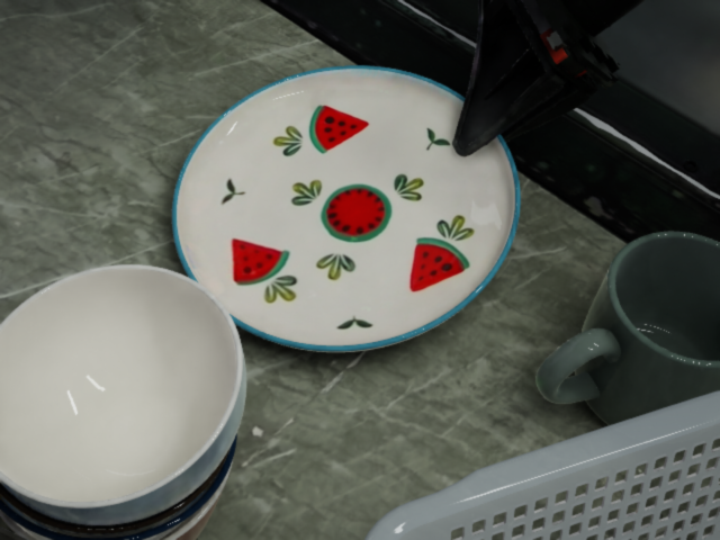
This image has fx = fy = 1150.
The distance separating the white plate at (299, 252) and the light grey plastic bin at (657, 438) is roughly 0.25m.
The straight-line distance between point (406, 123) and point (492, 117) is 0.06m.
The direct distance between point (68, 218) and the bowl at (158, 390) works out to 0.20m.
